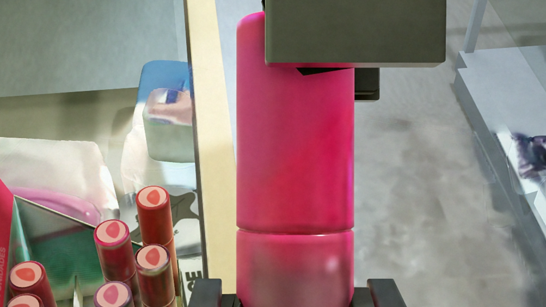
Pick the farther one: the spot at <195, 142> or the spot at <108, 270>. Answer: The spot at <195, 142>
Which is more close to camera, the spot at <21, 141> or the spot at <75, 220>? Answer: The spot at <75, 220>
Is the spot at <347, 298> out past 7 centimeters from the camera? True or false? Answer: True
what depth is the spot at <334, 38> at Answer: 8.2 centimeters
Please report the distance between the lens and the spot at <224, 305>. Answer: 10.1 centimeters
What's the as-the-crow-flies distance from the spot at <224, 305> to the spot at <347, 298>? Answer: 1.7 centimeters
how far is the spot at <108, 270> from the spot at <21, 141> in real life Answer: 19.6 centimeters
